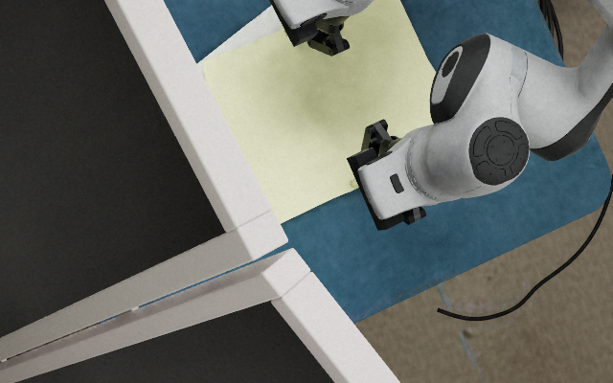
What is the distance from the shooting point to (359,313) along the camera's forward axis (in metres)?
2.149

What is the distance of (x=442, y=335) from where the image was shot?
2.969m

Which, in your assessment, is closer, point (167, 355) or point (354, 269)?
point (167, 355)

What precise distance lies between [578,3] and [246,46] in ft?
3.841

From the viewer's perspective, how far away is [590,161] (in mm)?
2292

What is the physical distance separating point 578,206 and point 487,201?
5.13 inches

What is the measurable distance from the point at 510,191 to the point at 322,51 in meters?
0.326

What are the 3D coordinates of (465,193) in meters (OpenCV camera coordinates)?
(0.171, 0.003, 1.897)

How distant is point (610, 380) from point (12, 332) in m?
1.605

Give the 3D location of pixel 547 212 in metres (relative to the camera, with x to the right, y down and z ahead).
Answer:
(0.307, 0.026, 2.259)

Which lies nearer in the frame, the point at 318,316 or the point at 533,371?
the point at 318,316

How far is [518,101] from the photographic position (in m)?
1.902

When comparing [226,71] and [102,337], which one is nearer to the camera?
[102,337]

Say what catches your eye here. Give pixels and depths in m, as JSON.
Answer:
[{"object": "white paper sheets", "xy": [243, 37], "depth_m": 2.146}]

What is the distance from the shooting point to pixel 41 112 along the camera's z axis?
129.2 cm

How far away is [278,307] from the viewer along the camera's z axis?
1.049 m

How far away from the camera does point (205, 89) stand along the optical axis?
104.0cm

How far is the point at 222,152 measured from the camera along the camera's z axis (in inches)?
40.82
